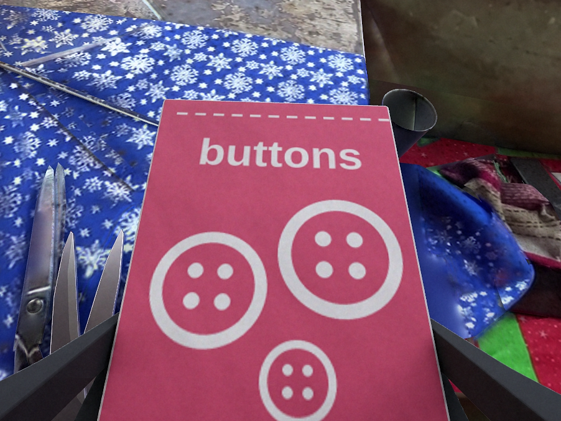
Say the depth of the thin metal rod at (114, 106). (Unit: centimeters)
Answer: 25.2 centimeters
Give me the range from the camera to the spot at pixel (37, 376). (Unit: centimeters)
Answer: 6.5 centimeters
The thin metal rod at (114, 106) and the spot at pixel (236, 382): distance, in centimeters?
Answer: 24.4 centimeters
Estimate, in the real 3D scene, the distance from the spot at pixel (92, 395) to the spot at pixel (320, 165). (Unit: centimeters)
Answer: 9.8 centimeters
Depth check: which is nearer the camera, the spot at pixel (277, 194) or the spot at pixel (51, 387)?
Answer: The spot at pixel (51, 387)
does the camera sit more than 5 centimeters from the spot at pixel (320, 165)
(yes/no)
Answer: Yes
